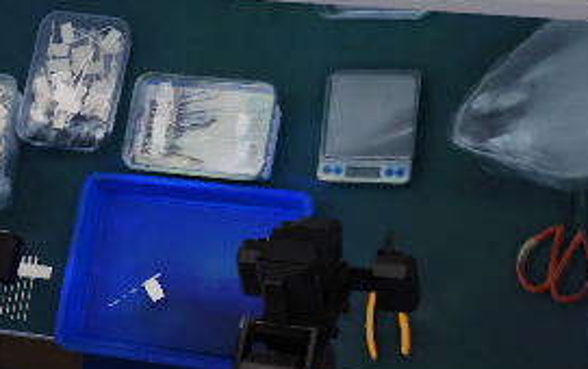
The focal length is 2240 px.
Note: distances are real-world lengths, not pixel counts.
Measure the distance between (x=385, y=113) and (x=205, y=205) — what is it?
0.817 feet

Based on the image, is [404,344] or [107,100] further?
[107,100]

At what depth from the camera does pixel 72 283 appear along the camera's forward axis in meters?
2.724

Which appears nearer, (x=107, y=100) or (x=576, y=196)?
(x=576, y=196)

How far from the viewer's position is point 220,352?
2672 mm

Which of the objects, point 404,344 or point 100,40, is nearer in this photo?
point 404,344

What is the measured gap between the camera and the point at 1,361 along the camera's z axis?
3327 millimetres

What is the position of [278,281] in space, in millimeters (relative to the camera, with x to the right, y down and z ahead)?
(-15, 92, 2144)

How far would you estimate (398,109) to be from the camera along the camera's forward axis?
8.723ft

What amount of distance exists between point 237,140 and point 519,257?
0.363 meters

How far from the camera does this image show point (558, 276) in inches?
100.97

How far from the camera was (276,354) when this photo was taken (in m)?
2.170

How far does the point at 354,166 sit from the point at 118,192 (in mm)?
306

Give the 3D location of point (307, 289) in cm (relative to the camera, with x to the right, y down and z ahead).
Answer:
(1.2, 10.1, 216.6)

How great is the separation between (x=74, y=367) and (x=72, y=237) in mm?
871

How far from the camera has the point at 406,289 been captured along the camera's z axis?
2261mm

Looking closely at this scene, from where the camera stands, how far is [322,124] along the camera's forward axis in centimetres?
268.7

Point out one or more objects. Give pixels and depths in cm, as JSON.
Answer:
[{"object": "silver digital scale", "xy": [367, 135], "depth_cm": 266.2}]
